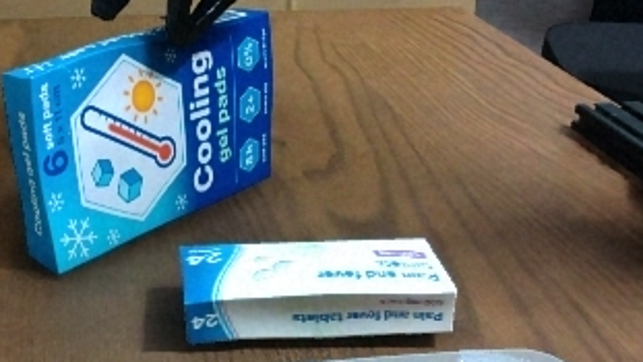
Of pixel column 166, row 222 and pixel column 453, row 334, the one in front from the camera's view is pixel column 453, row 334.
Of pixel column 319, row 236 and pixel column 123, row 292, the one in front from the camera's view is pixel column 123, row 292.
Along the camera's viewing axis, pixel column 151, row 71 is four hundred twenty-four millimetres out.
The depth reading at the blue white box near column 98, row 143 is four hundred four millimetres.
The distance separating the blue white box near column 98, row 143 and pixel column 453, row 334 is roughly one hundred ninety-six millimetres.
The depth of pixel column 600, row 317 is four hundred twelve millimetres.
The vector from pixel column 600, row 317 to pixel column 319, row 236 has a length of one hundred forty-five millimetres.
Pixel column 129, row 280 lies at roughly four hundred six millimetres from the camera.
